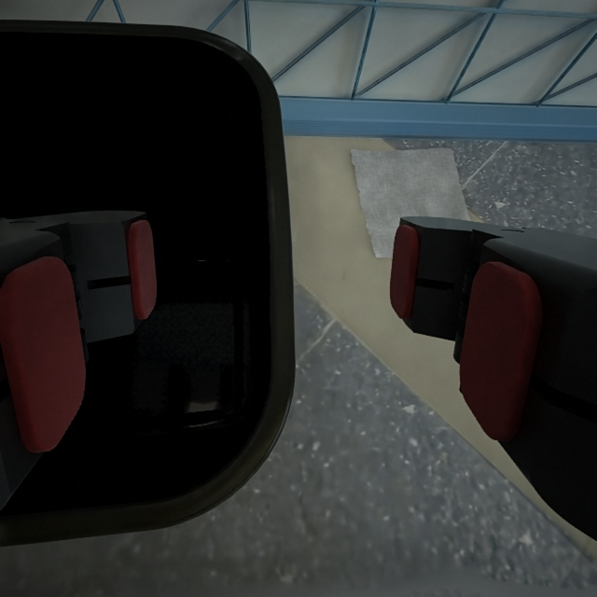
depth check: the spot at pixel x=173, y=369 beyond the spot at pixel x=146, y=492? Format: JSON Answer: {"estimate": true}
Depth reading at the spot at pixel x=11, y=447? (Unit: cm) Format: JSON Answer: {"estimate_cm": 6.3}
What distance separates the spot at pixel x=78, y=275 from the camera? (Unit: cm) Format: JSON Answer: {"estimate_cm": 11.8}
How far is the spot at pixel x=190, y=479 from me, looking through this camera? (Unit: cm) Format: JSON Answer: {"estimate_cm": 14.4}
Is the spot at pixel x=534, y=391 at a shallower depth than the spot at pixel x=237, y=360? Format: JSON Answer: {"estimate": true}
